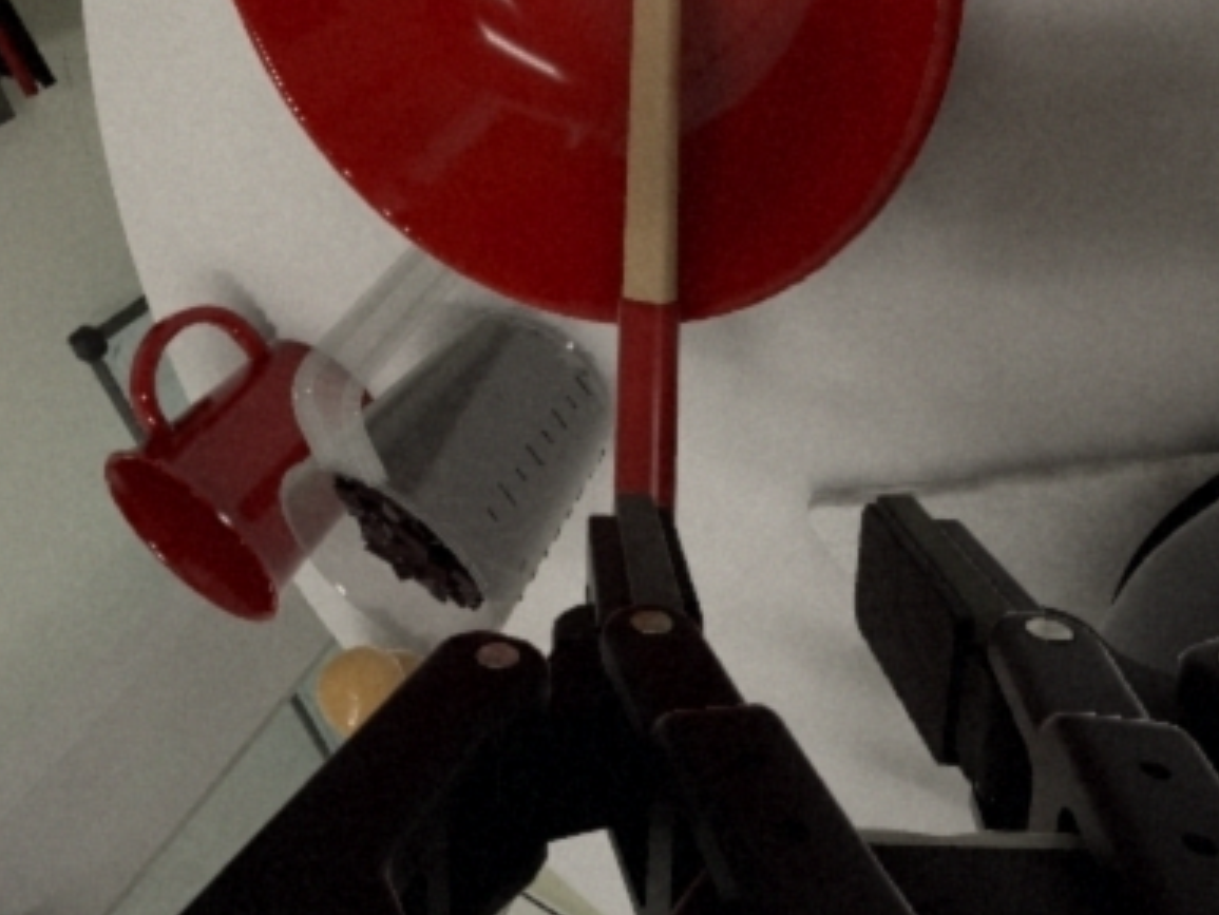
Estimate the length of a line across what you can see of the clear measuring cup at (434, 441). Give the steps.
Actual span ~ 11.0 cm
Endpoints: (341, 598), (513, 310)
Span in the image = sqrt((513 - 341)**2 + (598 - 310)**2) = 335 px
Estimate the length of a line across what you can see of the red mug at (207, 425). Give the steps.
Actual span ~ 12.8 cm
Endpoints: (203, 598), (211, 304)
Span in the image = sqrt((211 - 203)**2 + (598 - 304)**2) = 294 px
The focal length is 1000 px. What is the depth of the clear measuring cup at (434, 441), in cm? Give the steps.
Distance from the camera = focal length * actual span / span in the image = 1000 * 11.0 / 335 = 32.8 cm
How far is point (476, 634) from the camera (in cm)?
11.9
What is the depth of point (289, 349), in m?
0.420
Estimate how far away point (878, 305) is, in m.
0.256
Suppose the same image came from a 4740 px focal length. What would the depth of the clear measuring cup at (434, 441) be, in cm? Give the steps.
Distance from the camera = focal length * actual span / span in the image = 4740 * 11.0 / 335 = 155.6 cm
